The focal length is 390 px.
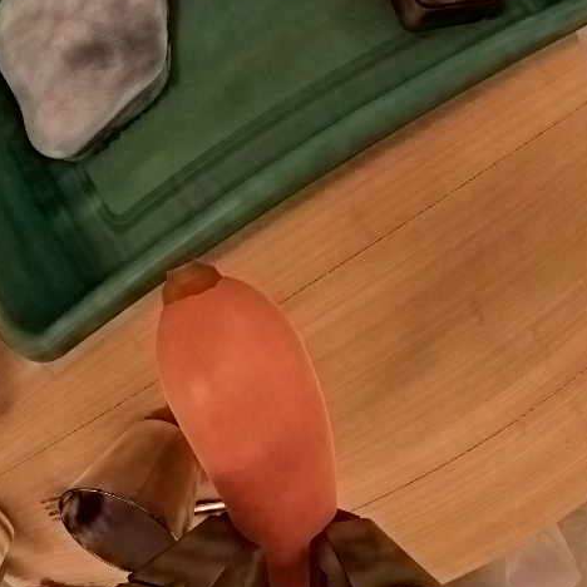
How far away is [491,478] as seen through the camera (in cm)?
23.1

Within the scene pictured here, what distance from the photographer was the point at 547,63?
15.7cm

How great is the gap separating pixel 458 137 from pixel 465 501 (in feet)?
0.789

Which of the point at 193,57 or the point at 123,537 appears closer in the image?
the point at 193,57

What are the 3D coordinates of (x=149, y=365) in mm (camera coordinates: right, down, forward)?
(-84, 43, 217)

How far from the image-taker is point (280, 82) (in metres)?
0.167

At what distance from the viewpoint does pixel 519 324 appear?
199 millimetres

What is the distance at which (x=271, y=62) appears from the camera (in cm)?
16.4

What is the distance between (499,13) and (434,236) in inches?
5.05

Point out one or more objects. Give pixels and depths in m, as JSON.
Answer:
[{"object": "curved pinkish food", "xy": [276, 399], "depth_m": 0.059}, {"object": "pale cloth", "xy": [90, 39], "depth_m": 0.144}]

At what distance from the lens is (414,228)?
0.188m

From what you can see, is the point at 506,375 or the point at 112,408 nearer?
the point at 506,375

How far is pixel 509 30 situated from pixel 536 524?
34.7 cm

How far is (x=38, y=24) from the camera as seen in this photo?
139mm

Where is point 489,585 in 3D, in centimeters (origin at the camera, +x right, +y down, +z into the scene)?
(27.1, 42.8, 41.0)

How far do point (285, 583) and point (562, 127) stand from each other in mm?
235

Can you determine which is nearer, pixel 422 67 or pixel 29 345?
pixel 29 345

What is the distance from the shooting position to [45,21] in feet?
0.458
